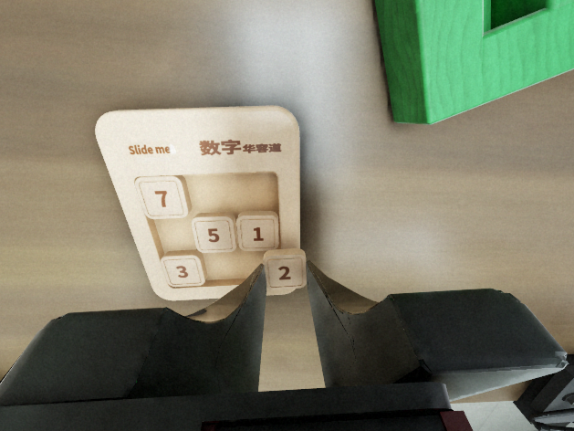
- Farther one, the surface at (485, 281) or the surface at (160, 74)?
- The surface at (485, 281).
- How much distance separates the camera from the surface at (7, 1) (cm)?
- Around 10.5 centimetres.
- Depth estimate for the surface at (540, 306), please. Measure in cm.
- Around 20.9 centimetres.
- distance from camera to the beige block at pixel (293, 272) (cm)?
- Around 14.3 centimetres.
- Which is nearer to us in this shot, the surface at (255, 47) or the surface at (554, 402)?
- The surface at (255, 47).
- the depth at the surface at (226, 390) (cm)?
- Around 6.1 centimetres.
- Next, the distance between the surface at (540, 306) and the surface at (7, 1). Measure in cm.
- Around 43.8 centimetres.
